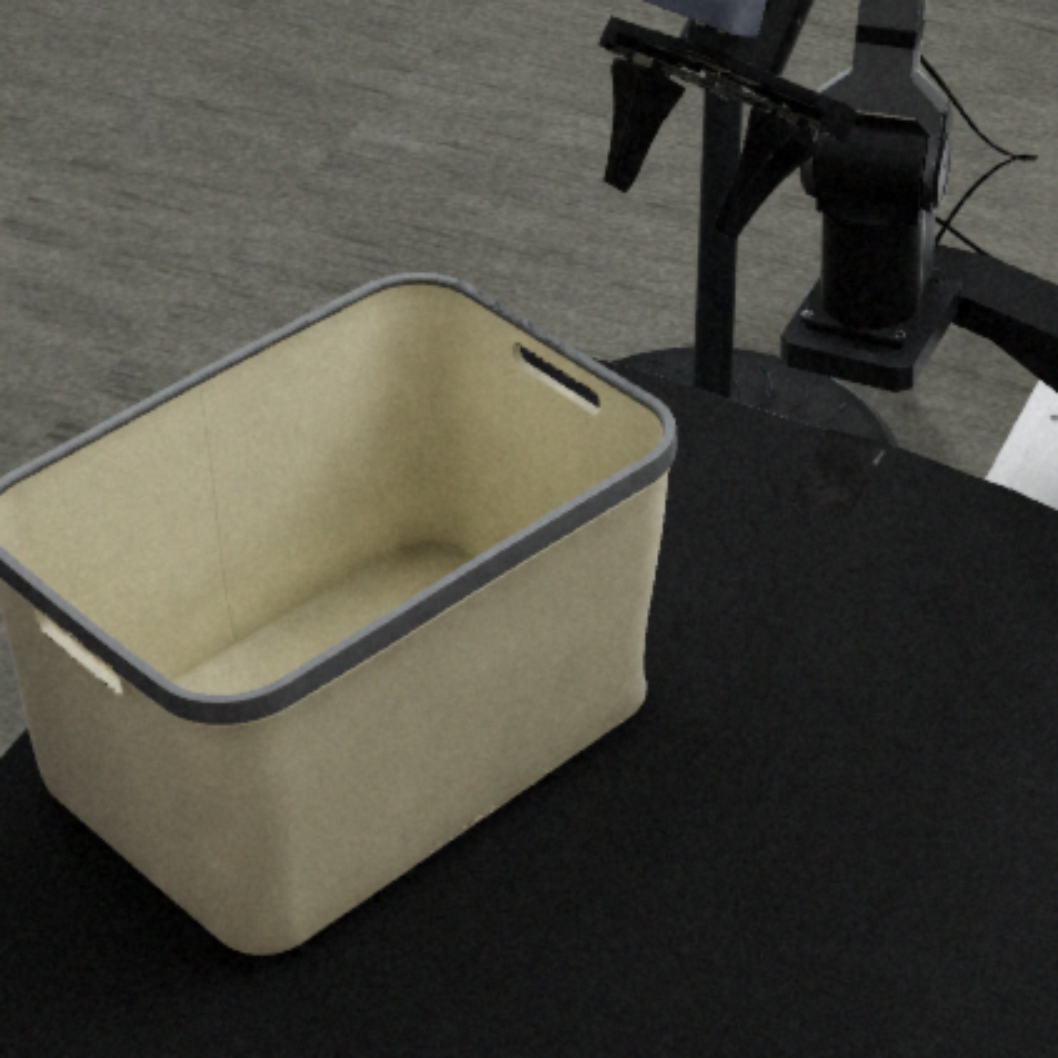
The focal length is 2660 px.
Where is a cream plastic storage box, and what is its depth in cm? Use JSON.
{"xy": [306, 669], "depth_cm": 133.1}
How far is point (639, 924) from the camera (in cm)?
147.6
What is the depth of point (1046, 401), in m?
2.172
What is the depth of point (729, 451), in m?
1.827
